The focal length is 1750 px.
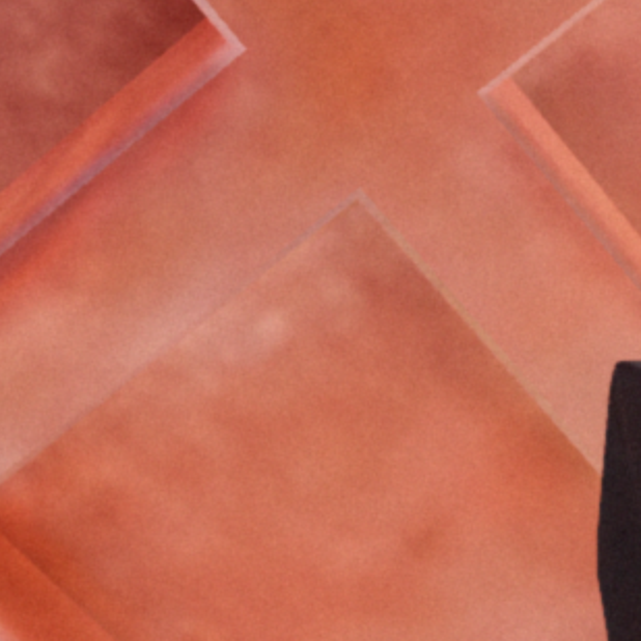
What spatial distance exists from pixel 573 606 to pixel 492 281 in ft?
0.16

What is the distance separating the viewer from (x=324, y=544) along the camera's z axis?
18.7cm

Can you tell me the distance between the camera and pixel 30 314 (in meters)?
0.16

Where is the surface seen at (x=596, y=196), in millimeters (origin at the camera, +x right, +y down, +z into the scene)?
(26, -12, 163)

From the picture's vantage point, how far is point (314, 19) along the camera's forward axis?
0.15 meters

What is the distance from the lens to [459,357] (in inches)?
6.97

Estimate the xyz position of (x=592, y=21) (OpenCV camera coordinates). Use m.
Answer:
(0.025, -0.028, 0.161)

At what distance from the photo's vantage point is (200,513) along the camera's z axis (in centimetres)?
18.4

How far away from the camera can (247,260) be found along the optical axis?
156 millimetres

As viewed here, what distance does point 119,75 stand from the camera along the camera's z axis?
16.2cm

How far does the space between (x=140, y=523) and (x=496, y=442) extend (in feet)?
0.12

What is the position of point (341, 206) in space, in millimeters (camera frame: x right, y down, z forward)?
(2, -10, 154)

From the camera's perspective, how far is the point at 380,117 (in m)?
0.15

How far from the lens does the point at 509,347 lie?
6.33 inches

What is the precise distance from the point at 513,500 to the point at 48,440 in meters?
0.05
